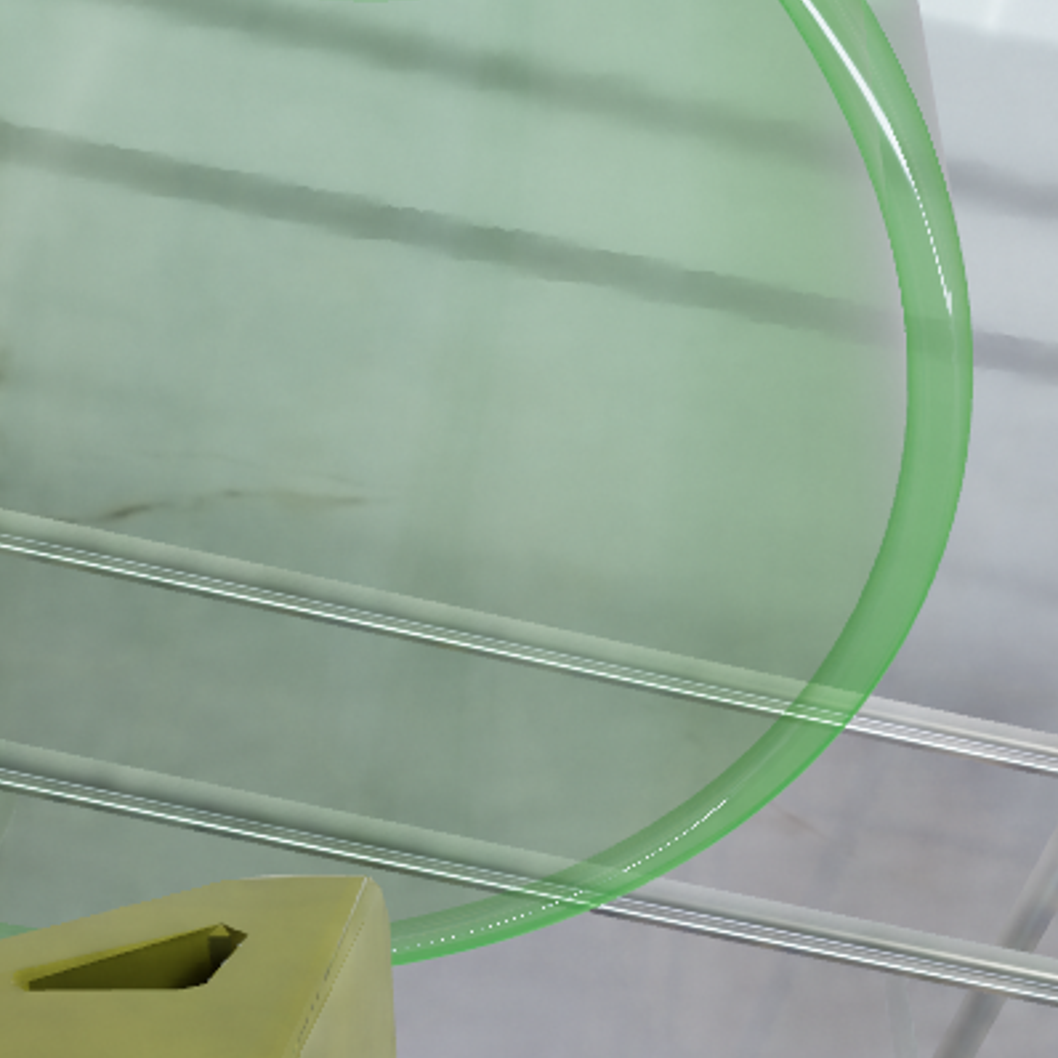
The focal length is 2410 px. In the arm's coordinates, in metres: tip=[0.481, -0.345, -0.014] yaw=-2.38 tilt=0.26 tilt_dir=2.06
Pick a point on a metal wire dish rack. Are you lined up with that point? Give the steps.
Metal wire dish rack: pixel (801, 923)
Going straight down, the gripper lands at: (880, 593)
Offset right in the picture ≈ -0.001 m
Offset up in the picture ≈ -0.071 m
Picture right, in the arm's axes = (cos(yaw), sin(yaw)) = (cos(-2.38), sin(-2.38)) = (-0.724, -0.690)
Picture up, in the arm's axes = (-sin(yaw), cos(yaw)) = (0.690, -0.724)
Move = offset right × picture right + offset up × picture up = -0.001 × (-0.724, -0.690) + (-0.071) × (0.690, -0.724) = (-0.048, 0.052) m
New position = tip + move = (0.481, -0.345) + (-0.048, 0.052) = (0.433, -0.293) m
Distance to move = √((-0.048)² + 0.052²) = 0.071 m
Lined up (within 0.02 m)? 0.071 ≥ 0.02, so no
